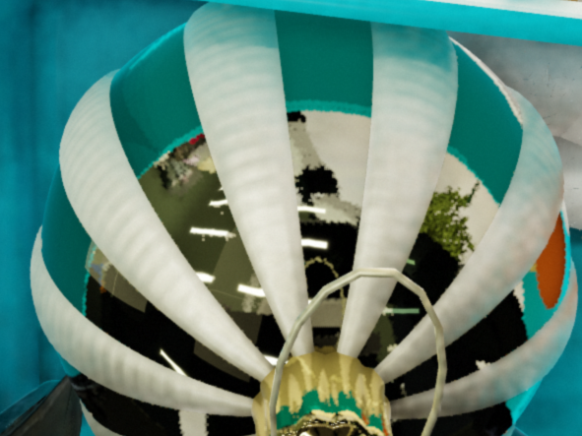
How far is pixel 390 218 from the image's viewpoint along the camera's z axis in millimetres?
66

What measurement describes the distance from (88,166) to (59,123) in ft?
0.195

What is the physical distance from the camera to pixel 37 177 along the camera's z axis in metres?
0.132

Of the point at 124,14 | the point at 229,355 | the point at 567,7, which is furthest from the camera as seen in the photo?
the point at 124,14

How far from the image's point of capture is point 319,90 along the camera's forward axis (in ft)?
0.230

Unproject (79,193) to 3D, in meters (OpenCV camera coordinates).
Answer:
(-0.022, -0.003, 0.074)

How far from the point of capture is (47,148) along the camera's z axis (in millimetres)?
130

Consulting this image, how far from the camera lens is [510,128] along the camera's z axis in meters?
0.078

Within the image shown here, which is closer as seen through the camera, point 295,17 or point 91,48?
point 295,17

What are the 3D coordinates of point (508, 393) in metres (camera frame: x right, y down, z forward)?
(0.022, 0.018, 0.074)

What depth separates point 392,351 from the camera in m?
0.067

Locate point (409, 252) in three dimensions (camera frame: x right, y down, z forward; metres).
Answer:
(0.011, 0.003, 0.066)

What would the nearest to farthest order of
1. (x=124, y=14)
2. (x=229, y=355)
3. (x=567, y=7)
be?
(x=229, y=355) → (x=567, y=7) → (x=124, y=14)

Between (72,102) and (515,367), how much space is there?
90 mm

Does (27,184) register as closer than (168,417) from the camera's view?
No

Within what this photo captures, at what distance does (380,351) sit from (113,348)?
0.027 metres

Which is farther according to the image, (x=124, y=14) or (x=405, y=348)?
(x=124, y=14)

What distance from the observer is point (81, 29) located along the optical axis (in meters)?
0.122

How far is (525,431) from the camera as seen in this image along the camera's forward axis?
16.1 centimetres

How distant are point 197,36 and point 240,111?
0.014 meters

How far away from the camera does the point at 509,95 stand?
8.4 centimetres
